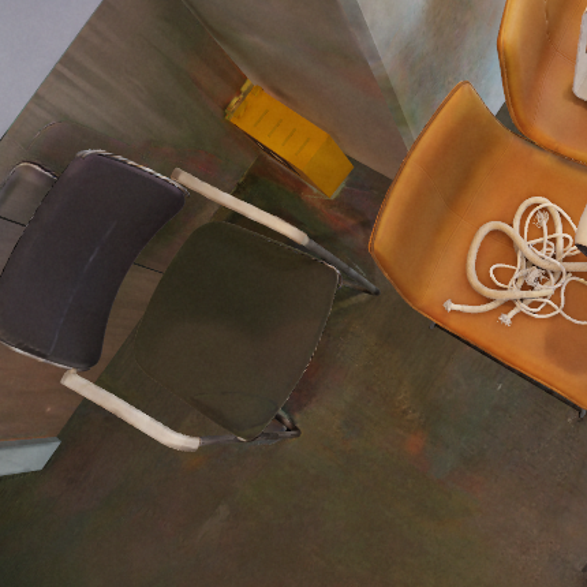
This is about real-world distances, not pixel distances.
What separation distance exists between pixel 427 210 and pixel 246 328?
704mm

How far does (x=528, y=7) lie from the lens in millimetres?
1079

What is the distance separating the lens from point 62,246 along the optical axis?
1.534m

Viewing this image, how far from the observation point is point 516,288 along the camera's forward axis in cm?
122.3

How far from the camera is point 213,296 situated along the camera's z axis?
176.2cm

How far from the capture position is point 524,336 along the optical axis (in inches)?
47.48

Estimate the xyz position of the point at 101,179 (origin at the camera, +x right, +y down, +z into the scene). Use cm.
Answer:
(-40.5, -25.3, 151.0)

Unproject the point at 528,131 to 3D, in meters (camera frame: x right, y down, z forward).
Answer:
(0.483, -0.333, 1.232)

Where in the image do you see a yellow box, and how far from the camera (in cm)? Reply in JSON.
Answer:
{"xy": [281, 137], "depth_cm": 196.5}

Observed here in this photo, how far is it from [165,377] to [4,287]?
1.472 ft

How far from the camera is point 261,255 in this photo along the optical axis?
5.661 feet

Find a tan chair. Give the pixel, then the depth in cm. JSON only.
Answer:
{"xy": [483, 156], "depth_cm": 123.1}

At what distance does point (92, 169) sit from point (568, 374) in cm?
109.3

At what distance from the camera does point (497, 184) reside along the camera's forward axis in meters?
1.268

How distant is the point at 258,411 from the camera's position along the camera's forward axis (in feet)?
5.466

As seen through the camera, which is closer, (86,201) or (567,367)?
(567,367)

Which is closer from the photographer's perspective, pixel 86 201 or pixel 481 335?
pixel 481 335

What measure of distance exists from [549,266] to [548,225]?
0.313 ft

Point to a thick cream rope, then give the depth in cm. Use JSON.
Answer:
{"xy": [474, 285], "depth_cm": 125.4}

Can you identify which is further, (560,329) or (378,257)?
(560,329)

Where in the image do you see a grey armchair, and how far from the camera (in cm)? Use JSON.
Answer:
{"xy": [74, 246], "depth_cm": 155.1}
